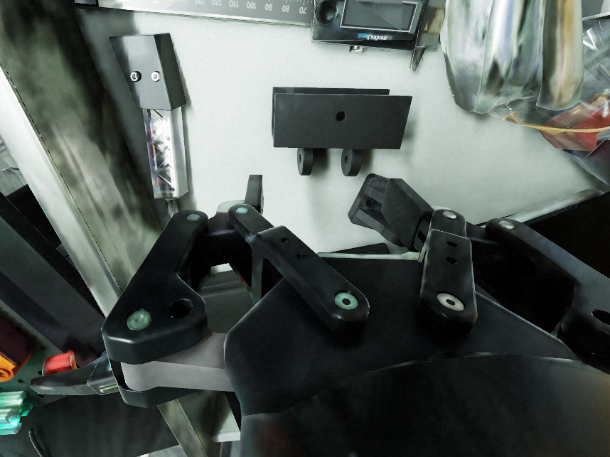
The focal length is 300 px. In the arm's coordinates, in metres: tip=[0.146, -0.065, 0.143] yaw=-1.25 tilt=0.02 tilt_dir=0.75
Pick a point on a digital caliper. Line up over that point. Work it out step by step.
Digital caliper: at (337, 15)
Spot straight below the gripper: (309, 155)
Error right in the picture ≈ 0.005 m
Error up in the picture ≈ 0.087 m
Picture right, in the arm's axes = (cos(yaw), sin(yaw)) = (cos(-1.25), sin(-1.25)) = (0.315, -0.949)
Picture up, in the arm's axes = (-sin(yaw), cos(yaw)) = (0.949, 0.315)
Move = error right × picture right + error up × picture up = 0.005 × (0.315, -0.949) + 0.087 × (0.949, 0.315) = (0.084, 0.023) m
Target = tip + move = (0.146, -0.065) + (0.084, 0.023) = (0.230, -0.042) m
Length of the move = √(0.084² + 0.023²) = 0.087 m
Lined up already (within 0.02 m)? 0.087 ≥ 0.02, so no
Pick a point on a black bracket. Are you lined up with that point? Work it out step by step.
Black bracket: at (334, 121)
Spot straight below the gripper: (309, 155)
Error right in the picture ≈ 0.006 m
Error up in the picture ≈ 0.034 m
Picture right, in the arm's axes = (cos(yaw), sin(yaw)) = (cos(-1.25), sin(-1.25)) = (0.315, -0.949)
Picture up, in the arm's axes = (-sin(yaw), cos(yaw)) = (0.949, 0.315)
Move = error right × picture right + error up × picture up = 0.006 × (0.315, -0.949) + 0.034 × (0.949, 0.315) = (0.034, 0.005) m
Target = tip + move = (0.146, -0.065) + (0.034, 0.005) = (0.180, -0.060) m
Length of the move = √(0.034² + 0.005²) = 0.034 m
Lined up (within 0.02 m)? 0.034 ≥ 0.02, so no
